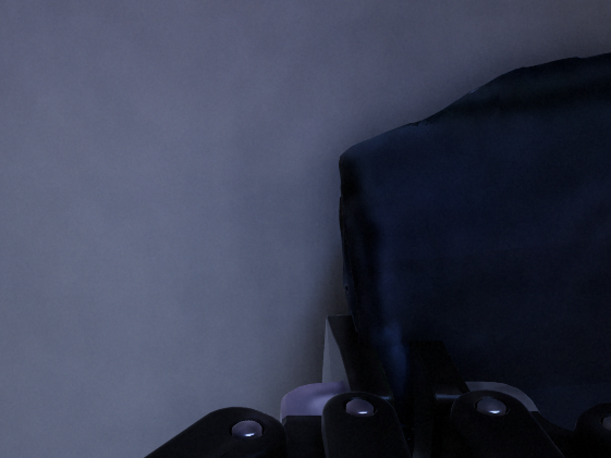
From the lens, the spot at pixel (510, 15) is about 180 mm away.
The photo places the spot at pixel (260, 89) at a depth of 173 mm.
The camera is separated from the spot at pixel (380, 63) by 177 mm.
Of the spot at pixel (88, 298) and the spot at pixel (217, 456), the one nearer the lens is the spot at pixel (217, 456).
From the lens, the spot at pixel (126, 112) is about 169 mm away.
